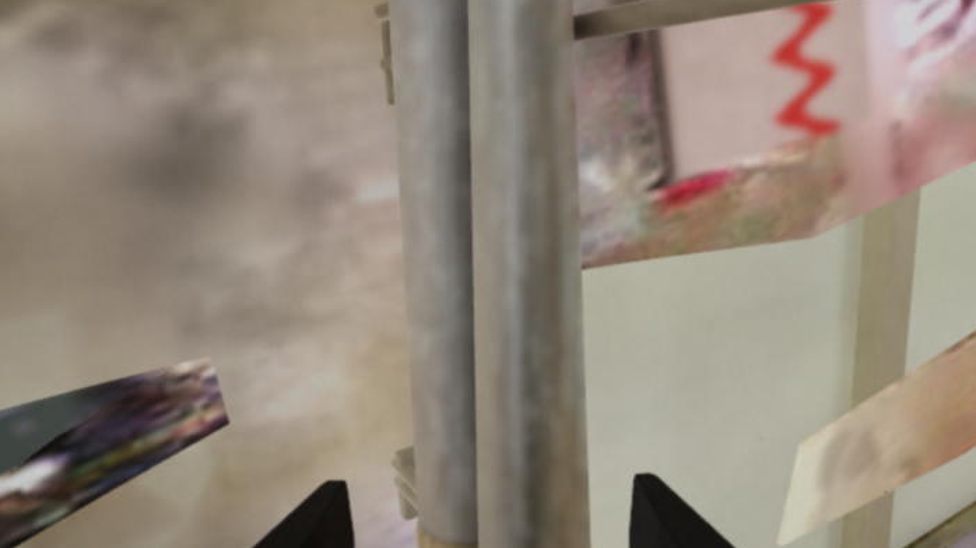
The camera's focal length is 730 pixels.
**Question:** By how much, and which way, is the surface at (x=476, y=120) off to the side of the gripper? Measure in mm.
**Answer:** 2 mm left

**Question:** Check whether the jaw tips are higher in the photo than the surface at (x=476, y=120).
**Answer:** no

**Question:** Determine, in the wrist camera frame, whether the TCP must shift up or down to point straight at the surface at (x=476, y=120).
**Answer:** up

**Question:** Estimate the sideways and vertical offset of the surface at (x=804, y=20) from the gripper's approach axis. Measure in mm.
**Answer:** 77 mm right, 57 mm up

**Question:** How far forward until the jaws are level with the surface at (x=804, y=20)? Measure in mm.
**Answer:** 104 mm

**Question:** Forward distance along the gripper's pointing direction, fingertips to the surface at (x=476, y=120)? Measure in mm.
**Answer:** 40 mm

